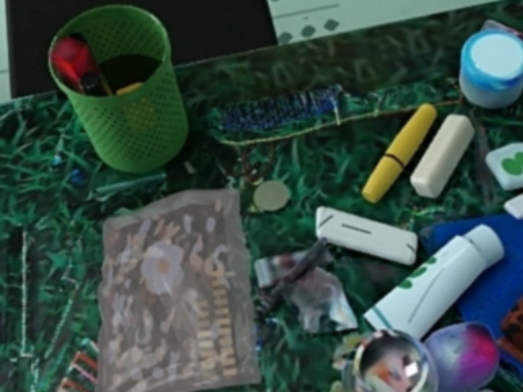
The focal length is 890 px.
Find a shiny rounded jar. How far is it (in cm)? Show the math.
Location: (375, 387)
Opposite edges: (343, 386), (437, 386)
Apparent size = 437 - 343 = 94 px
Physical size ≈ 5.7 cm
Depth = focal length · physical size / apparent size = 890 · 5.7 / 94 = 54.0 cm
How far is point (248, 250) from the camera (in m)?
0.66
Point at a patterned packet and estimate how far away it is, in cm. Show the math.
Location: (161, 305)
Opposite edges: (98, 304), (250, 290)
Apparent size = √((250 - 98)² + (304 - 290)²) = 153 px
Physical size ≈ 10.6 cm
Depth = focal length · physical size / apparent size = 890 · 10.6 / 153 = 61.7 cm
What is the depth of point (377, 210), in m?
0.67
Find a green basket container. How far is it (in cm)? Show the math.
Location: (117, 75)
Opposite edges: (85, 12), (171, 159)
Apparent size = √((171 - 85)² + (159 - 12)²) = 170 px
Physical size ≈ 12.7 cm
Depth = focal length · physical size / apparent size = 890 · 12.7 / 170 = 66.5 cm
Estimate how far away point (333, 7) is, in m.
1.74
